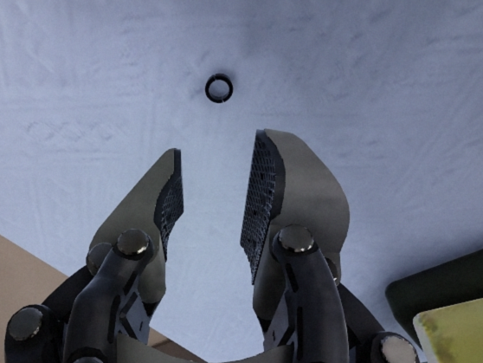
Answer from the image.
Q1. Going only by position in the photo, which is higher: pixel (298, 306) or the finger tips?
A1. the finger tips

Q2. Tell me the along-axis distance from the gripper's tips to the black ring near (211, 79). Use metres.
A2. about 0.046 m

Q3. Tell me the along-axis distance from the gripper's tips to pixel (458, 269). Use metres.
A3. about 0.014 m

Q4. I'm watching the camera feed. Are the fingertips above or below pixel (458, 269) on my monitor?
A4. above

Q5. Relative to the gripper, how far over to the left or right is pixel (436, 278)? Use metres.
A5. right 0.150 m

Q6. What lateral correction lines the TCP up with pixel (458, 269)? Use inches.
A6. right 6.3 in

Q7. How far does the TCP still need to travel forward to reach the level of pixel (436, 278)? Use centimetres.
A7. about 1.0 cm

